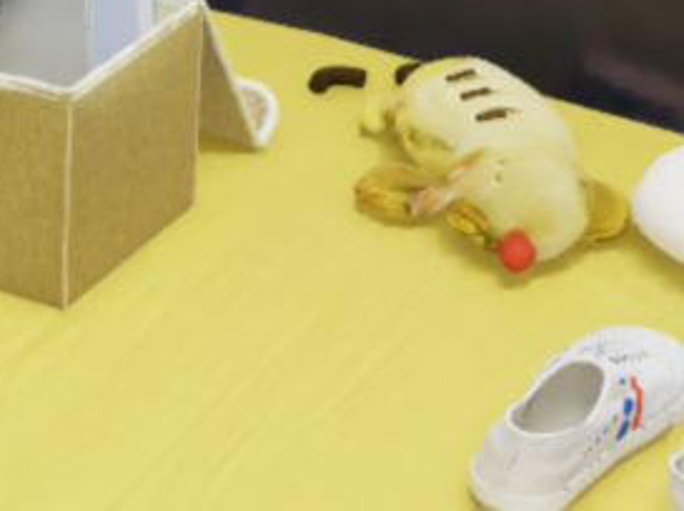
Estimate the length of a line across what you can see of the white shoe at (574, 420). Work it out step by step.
Actual size ≈ 8.1 cm
Opposite edges: (538, 374), (613, 470)
Size in pixels = √((613 − 538)² + (470 − 374)²) = 122 px
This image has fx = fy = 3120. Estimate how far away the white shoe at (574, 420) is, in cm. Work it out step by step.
Distance from the camera = focal length × actual size / size in pixels = 3120 × 8.1 / 122 = 207.1 cm
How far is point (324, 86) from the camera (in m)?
2.498
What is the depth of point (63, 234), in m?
2.153
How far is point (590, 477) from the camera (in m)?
1.958
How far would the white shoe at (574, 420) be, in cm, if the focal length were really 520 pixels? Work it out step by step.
Distance from the camera = focal length × actual size / size in pixels = 520 × 8.1 / 122 = 34.5 cm
